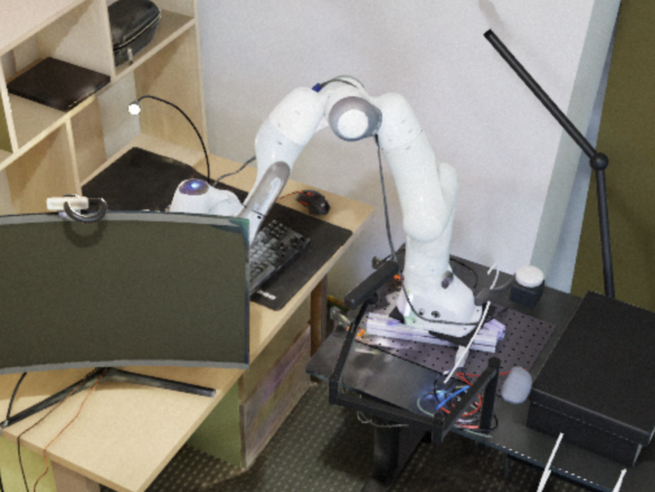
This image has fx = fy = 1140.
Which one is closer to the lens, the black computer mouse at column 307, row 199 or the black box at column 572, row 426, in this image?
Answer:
The black box
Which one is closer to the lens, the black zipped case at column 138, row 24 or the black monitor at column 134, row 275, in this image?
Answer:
The black monitor
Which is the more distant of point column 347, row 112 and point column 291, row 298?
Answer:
Point column 291, row 298
